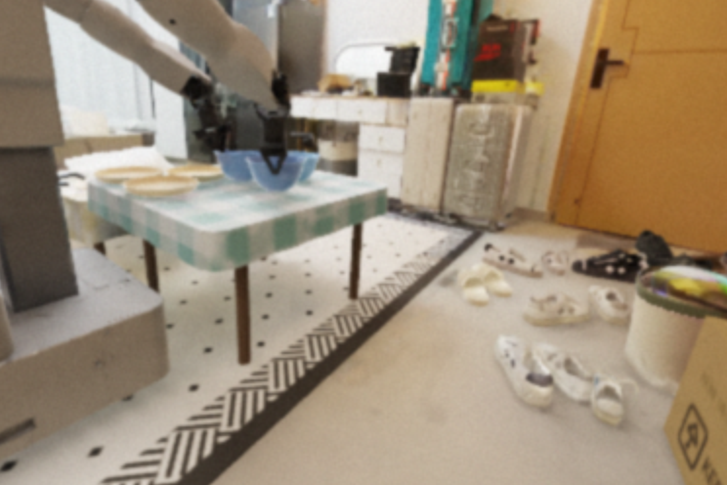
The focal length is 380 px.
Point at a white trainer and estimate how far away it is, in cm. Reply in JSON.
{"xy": [528, 386], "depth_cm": 94.8}
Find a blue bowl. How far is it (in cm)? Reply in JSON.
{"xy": [278, 180], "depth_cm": 103.1}
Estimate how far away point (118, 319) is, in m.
0.799
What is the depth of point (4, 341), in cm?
66.3
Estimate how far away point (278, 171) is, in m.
1.006
